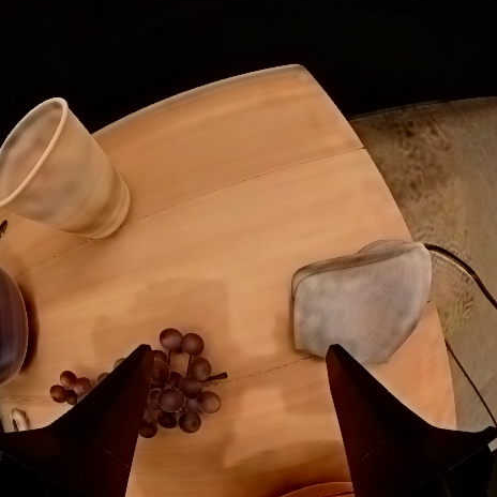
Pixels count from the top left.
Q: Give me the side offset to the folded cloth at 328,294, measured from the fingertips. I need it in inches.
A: Looks like 2.3 inches right.
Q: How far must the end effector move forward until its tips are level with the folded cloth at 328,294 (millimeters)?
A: The folded cloth at 328,294 is 57 millimeters ahead.
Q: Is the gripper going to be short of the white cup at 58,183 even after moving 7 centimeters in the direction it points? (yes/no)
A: no
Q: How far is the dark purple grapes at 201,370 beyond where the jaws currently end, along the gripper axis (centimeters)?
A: 2.8 centimeters in the pointing direction.
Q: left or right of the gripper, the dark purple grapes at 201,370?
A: My answer: left.
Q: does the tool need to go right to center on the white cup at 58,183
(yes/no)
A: no
